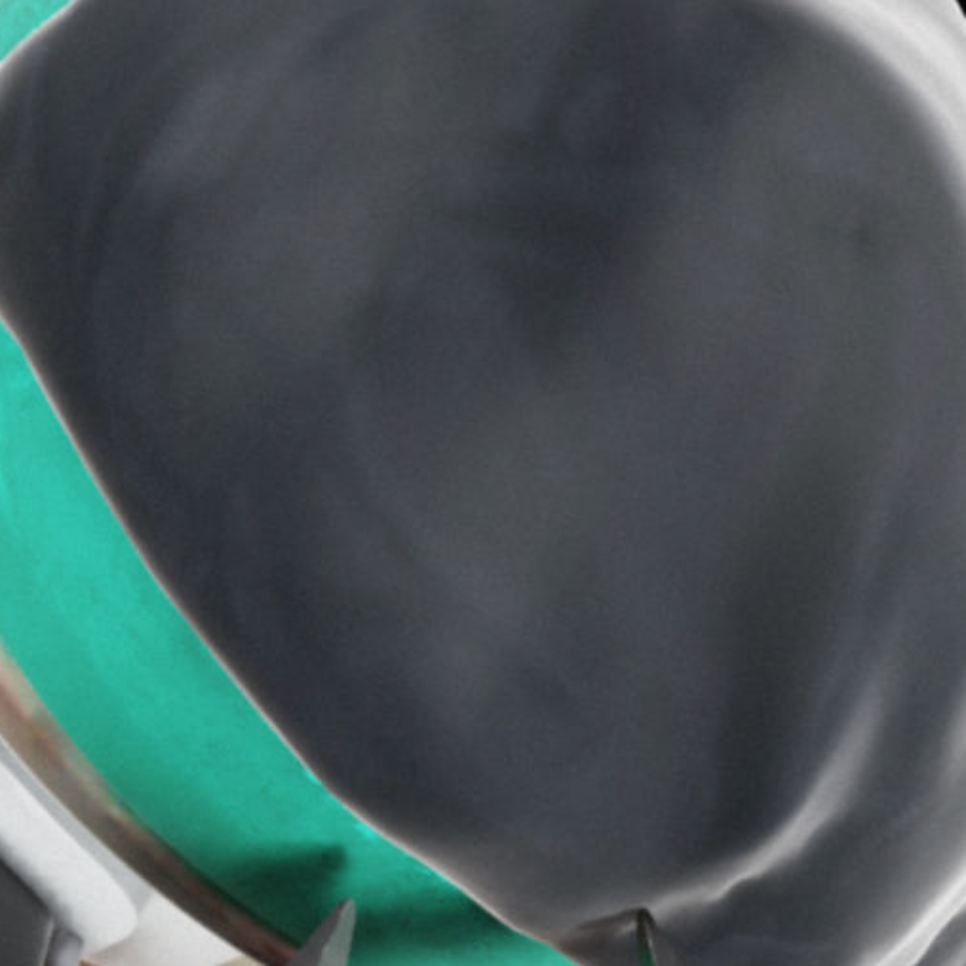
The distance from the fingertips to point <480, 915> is 4.3 centimetres.
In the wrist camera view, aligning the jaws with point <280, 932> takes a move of 6.7 centimetres to the left and 4.4 centimetres down.
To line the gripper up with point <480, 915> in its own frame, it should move 0.7 centimetres to the left and 3.6 centimetres down.
